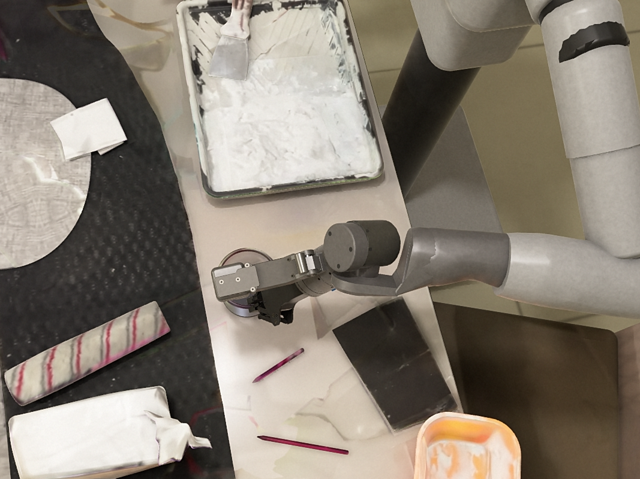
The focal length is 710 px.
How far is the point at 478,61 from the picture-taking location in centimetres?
111.6

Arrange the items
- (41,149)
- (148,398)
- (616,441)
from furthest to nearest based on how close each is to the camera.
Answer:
(616,441) > (41,149) > (148,398)

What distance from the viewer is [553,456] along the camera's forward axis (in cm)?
142.9

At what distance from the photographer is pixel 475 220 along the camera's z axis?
1.821m

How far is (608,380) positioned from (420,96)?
0.736 meters

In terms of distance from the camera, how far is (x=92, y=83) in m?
1.216

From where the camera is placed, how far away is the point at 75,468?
93.9cm

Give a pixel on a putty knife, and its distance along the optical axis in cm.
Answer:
(233, 42), 123.5 cm

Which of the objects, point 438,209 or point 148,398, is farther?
point 438,209

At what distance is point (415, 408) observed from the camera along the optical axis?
3.610 ft

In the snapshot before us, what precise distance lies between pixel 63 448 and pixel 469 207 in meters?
1.199

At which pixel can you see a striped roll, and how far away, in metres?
(119, 342), 1.040 metres

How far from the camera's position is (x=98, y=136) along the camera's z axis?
3.879ft

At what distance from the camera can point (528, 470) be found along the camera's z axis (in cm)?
141.4

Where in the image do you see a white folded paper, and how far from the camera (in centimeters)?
(85, 121), 119.0 centimeters

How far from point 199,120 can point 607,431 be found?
3.381 ft

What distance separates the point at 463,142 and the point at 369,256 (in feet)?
3.782

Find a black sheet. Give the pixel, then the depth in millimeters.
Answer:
(401,394), 1105 millimeters

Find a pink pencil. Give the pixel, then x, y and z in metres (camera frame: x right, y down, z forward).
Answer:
[320,447], at (0.001, 0.314, 1.072)

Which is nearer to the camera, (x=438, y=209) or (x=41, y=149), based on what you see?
(x=41, y=149)

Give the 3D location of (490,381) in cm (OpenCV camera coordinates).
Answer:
(35.5, 29.4, 146.6)

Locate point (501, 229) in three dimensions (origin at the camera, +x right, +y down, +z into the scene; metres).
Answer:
(0.470, -0.026, 1.825)
